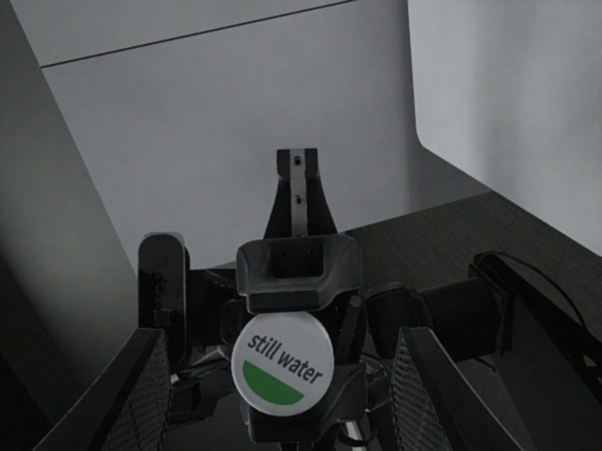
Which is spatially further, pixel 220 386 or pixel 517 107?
pixel 220 386

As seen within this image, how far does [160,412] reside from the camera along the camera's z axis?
102 millimetres

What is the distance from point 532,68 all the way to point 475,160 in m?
0.17

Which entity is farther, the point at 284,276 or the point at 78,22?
the point at 78,22

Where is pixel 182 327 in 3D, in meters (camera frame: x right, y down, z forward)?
(-0.064, 0.055, 0.244)

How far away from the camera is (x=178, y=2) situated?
0.64 meters

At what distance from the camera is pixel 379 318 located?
54.2 centimetres

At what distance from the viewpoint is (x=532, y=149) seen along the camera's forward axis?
475 mm

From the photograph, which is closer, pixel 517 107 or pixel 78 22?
pixel 517 107

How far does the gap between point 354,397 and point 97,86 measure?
0.64 m

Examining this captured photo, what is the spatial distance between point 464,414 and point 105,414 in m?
0.06

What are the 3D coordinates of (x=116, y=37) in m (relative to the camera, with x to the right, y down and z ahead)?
(-0.261, -0.266, 0.643)

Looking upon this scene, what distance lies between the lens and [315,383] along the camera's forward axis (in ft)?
0.44

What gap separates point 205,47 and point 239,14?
0.07 metres

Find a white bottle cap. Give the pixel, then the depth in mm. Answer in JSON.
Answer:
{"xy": [299, 353], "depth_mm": 135}

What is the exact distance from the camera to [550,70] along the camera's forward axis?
42.0cm

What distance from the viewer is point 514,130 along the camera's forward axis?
0.50 meters

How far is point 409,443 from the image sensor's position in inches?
3.72
